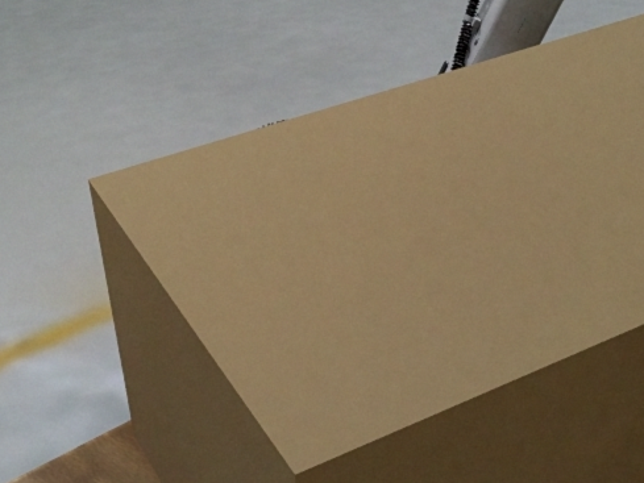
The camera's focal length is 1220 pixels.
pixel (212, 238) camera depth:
701 mm
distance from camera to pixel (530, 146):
768 mm
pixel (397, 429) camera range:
577 mm
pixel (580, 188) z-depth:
730 mm
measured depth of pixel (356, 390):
599 mm
